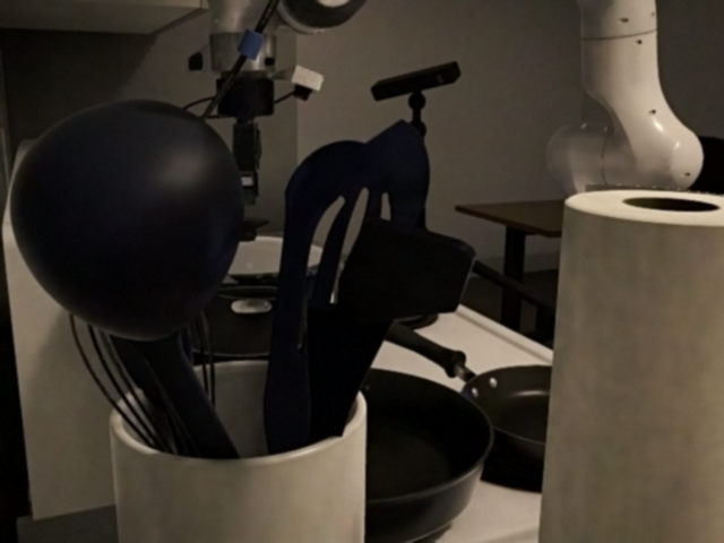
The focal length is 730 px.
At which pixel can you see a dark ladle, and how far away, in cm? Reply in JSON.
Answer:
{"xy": [143, 170], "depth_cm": 22.5}

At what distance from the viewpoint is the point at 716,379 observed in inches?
11.66

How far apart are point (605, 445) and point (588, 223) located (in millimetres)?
96

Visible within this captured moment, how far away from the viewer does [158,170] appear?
227 millimetres

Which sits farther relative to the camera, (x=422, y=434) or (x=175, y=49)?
(x=175, y=49)

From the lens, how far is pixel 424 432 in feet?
2.350

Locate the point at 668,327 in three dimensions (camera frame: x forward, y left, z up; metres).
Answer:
(0.293, -0.123, -0.023)

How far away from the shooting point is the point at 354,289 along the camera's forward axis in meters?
0.265

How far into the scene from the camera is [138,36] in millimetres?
1577

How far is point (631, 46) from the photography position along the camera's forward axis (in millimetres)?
1076

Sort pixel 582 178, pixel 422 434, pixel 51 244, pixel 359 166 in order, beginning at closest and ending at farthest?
1. pixel 51 244
2. pixel 359 166
3. pixel 422 434
4. pixel 582 178

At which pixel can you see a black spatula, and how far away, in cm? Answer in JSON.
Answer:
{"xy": [356, 330], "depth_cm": 28.6}

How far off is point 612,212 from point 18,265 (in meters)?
0.286

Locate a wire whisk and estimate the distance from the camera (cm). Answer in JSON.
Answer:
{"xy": [103, 334], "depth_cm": 30.5}

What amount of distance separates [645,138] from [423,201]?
2.701 feet

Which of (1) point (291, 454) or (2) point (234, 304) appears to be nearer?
(1) point (291, 454)

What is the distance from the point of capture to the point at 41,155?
0.231 metres

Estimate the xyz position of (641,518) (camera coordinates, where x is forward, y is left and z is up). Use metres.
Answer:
(0.313, -0.120, -0.106)

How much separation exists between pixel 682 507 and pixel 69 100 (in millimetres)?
1527

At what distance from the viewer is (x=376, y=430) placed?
0.719 meters

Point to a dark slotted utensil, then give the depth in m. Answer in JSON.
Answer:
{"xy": [343, 170], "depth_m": 0.364}
